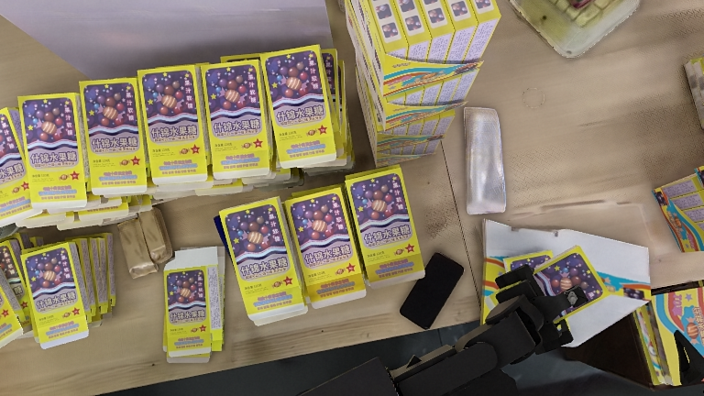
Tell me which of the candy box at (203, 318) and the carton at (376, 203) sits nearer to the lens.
Closer: the carton
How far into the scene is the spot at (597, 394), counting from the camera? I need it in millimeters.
1784 mm from the camera.
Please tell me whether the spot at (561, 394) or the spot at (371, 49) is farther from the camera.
That's the spot at (561, 394).
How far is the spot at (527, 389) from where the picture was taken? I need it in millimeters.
Estimated at 1797 mm.
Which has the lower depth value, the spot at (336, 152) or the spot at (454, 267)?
The spot at (336, 152) is the nearer one.
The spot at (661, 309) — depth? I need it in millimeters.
It's about 1184 mm away.
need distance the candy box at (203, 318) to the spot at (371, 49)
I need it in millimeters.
Just about 740 mm.
